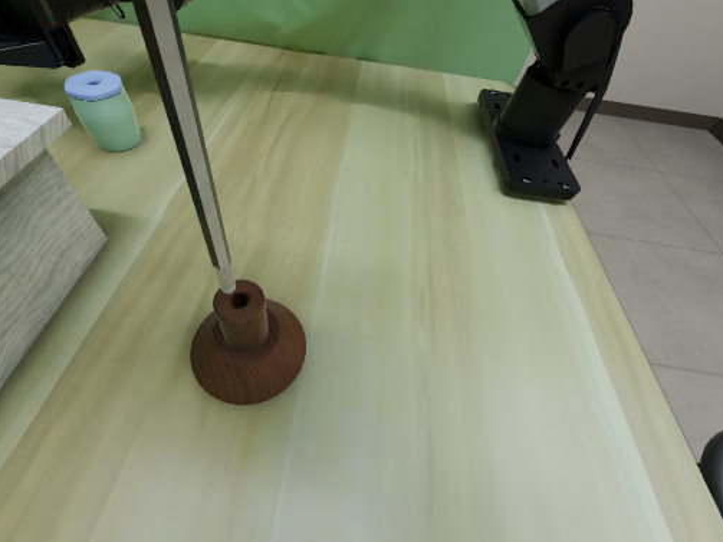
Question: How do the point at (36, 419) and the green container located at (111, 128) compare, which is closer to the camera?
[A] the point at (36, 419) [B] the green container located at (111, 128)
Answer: A

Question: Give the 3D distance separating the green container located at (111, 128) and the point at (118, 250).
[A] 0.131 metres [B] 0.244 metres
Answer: A

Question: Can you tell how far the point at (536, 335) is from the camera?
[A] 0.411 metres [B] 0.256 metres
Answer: B

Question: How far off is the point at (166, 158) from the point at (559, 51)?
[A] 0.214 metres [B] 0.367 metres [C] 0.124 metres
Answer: B

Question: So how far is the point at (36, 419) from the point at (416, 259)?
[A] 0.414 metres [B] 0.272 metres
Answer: B

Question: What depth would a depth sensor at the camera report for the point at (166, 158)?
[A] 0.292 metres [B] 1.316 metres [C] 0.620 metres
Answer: A

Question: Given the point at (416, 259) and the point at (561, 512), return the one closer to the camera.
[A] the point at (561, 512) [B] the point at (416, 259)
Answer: A

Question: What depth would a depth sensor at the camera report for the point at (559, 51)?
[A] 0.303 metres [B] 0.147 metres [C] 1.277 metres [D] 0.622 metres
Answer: A

